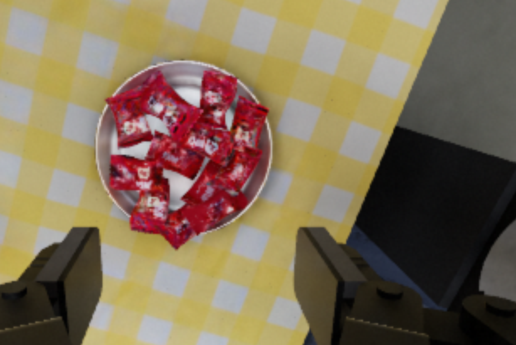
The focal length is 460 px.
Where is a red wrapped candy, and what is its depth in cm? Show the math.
Pixel: (155, 88)
Opposite edges: (143, 83), (190, 127)
Size in the image = √((190 − 143)² + (127 − 83)²) = 64 px
True size ≈ 4.9 cm
Depth = focal length × true size / size in the image = 460 × 4.9 / 64 = 35.2 cm
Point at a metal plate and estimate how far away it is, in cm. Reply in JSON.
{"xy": [101, 153], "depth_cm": 36.5}
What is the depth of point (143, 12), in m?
0.347
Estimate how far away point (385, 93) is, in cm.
36.5
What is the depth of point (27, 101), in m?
0.366
